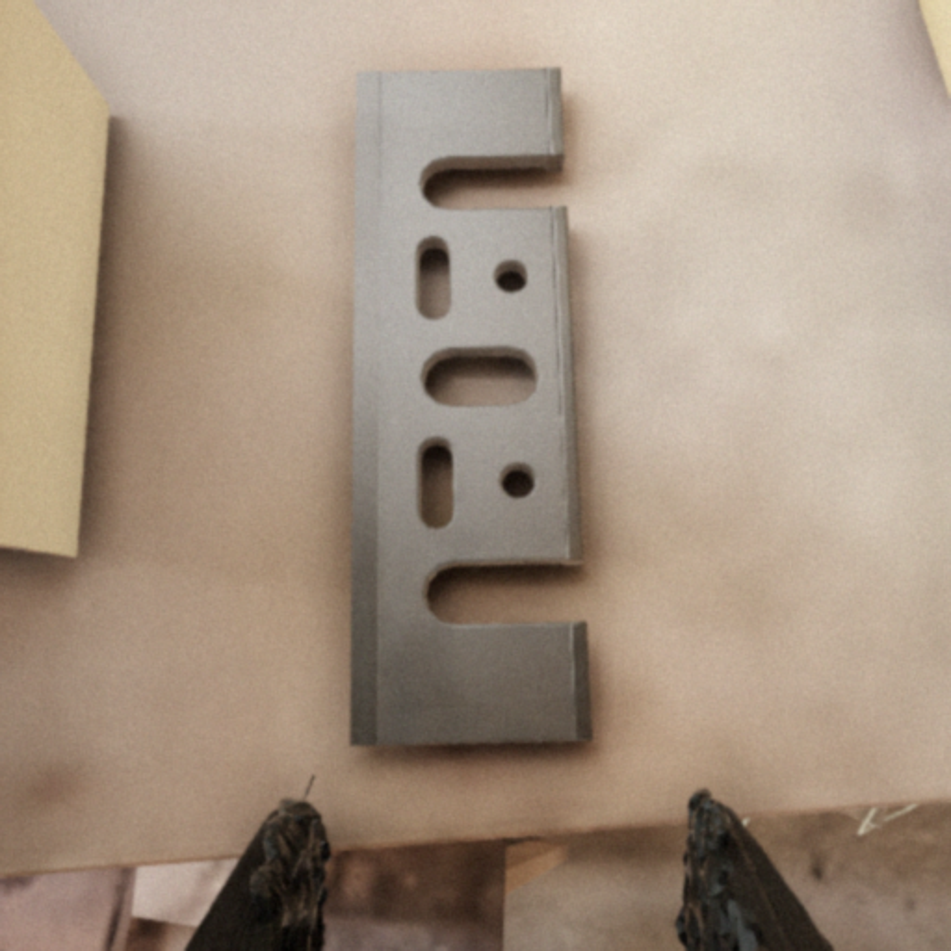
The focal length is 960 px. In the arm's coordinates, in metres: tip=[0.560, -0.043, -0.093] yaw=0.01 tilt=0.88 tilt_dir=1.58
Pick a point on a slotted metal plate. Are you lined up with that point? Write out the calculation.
Slotted metal plate: at (513, 686)
Spot straight below the gripper: (498, 823)
Gap right in the picture: about 0.001 m
Gap up in the picture: about 0.016 m
Picture right, in the arm's axes = (cos(yaw), sin(yaw)) = (cos(0.01), sin(0.01)) = (1.000, 0.010)
Picture up, in the arm's axes = (-sin(yaw), cos(yaw)) = (-0.010, 1.000)
Move = gap right * picture right + gap up * picture up = 0.001 * (1.000, 0.010) + 0.016 * (-0.010, 1.000) = (0.001, 0.016) m
New position = tip + move = (0.560, -0.043) + (0.001, 0.016) = (0.561, -0.027) m
Length of the move = sqrt(0.001^2 + 0.016^2) = 0.016 m
Lined up (within 0.02 m)? 0.016 < 0.02, so yes
